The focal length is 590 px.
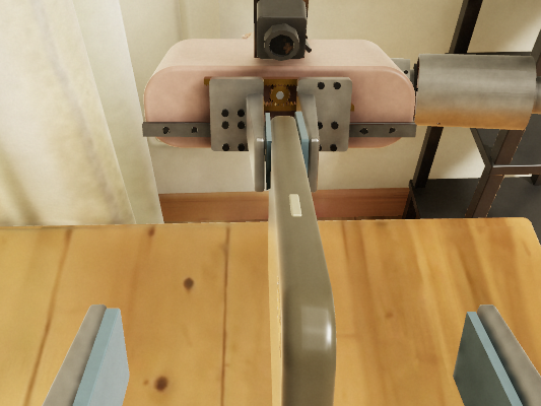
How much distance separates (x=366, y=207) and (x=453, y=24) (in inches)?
17.48

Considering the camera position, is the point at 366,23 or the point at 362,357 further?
the point at 366,23

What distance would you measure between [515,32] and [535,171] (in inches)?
11.97

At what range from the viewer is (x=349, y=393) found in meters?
0.466

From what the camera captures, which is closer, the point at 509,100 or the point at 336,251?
the point at 509,100

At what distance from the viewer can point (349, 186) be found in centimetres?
126.1

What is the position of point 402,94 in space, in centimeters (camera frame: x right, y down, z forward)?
(6.9, -5.7, 31.3)

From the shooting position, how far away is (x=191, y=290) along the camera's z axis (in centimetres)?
52.6

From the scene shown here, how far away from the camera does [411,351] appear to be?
49.1 cm

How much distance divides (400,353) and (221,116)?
0.932 ft

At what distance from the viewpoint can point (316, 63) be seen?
1.030ft

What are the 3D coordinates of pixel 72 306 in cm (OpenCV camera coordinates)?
(-17.3, 9.0, 51.4)

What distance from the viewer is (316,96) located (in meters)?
0.299

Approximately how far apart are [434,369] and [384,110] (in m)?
0.257

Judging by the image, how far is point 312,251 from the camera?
143mm

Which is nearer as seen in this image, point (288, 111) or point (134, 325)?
point (288, 111)

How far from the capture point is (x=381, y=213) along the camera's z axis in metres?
1.311
